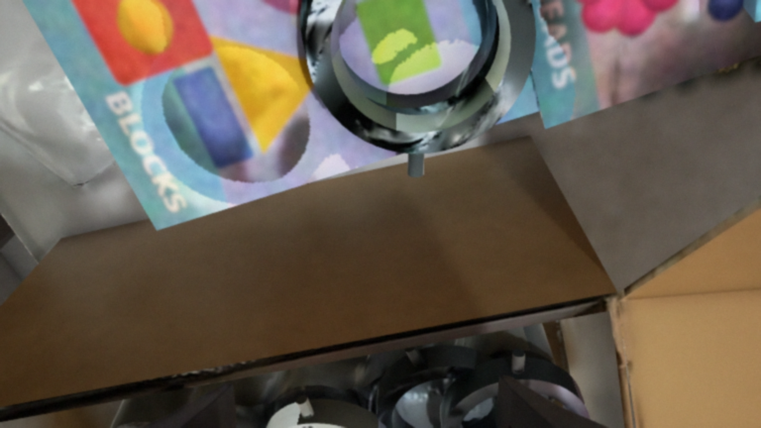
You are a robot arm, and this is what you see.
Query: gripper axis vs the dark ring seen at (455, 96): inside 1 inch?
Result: No.
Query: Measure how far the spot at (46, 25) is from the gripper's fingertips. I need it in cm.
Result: That's about 14.1 centimetres.
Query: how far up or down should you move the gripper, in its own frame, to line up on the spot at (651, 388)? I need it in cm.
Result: It's 2.4 centimetres down in the gripper's frame.
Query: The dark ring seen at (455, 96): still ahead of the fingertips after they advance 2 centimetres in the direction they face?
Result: Yes.
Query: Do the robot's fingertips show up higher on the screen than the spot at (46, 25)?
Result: No.
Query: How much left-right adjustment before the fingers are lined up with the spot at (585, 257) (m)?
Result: Estimate: 0.076 metres to the right.
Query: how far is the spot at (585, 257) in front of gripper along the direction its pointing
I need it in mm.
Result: About 54 millimetres along the axis.
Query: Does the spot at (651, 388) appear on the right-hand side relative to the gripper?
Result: Yes.
